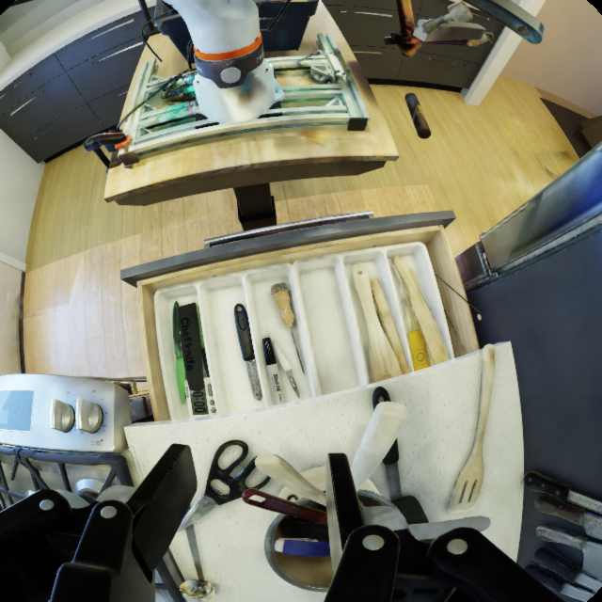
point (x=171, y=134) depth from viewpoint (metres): 0.459
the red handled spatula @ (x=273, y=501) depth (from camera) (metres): 0.243
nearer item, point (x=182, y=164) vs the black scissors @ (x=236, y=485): black scissors @ (x=236, y=485)
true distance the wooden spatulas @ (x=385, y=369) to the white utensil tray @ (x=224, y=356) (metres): 0.311
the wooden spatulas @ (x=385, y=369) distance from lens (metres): 0.504
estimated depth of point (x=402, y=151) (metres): 1.552
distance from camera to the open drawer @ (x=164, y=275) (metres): 0.489
